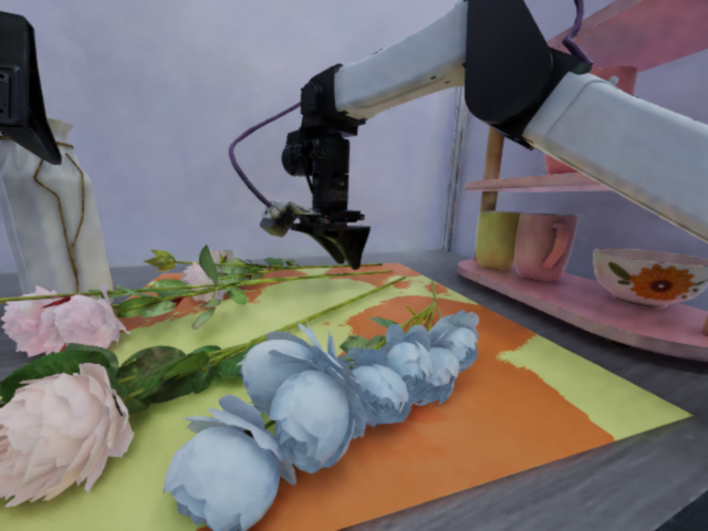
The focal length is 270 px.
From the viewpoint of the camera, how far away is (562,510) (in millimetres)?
146

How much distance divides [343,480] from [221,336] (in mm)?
218

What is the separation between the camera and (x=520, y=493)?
154 millimetres

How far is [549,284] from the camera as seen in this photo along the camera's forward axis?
0.445 meters

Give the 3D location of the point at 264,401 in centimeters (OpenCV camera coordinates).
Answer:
(-5.4, 8.2, 16.6)

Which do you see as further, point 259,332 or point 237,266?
point 237,266

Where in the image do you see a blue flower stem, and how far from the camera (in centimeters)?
(301, 410), 13.5 centimeters

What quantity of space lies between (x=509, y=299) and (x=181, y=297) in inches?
19.20

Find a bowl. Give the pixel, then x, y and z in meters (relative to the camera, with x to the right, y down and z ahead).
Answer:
(660,269), at (0.360, 0.005, 0.320)

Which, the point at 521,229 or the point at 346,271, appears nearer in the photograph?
the point at 521,229

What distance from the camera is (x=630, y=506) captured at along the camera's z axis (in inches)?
5.86

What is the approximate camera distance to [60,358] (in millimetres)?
171

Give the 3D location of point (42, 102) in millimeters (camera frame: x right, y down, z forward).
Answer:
(-302, -158, 265)

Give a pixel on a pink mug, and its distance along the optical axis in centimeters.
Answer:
(534, 261), 45.2 centimeters

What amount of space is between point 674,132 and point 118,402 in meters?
0.393

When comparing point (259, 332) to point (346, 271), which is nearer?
point (259, 332)

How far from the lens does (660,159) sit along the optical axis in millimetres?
187

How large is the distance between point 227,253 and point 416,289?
1.134 ft

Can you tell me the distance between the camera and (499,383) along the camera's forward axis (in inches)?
9.59

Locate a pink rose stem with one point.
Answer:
[43, 323]

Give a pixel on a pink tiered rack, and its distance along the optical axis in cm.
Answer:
(679, 333), 28.6 cm

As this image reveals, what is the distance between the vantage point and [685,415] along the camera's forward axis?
0.692 ft
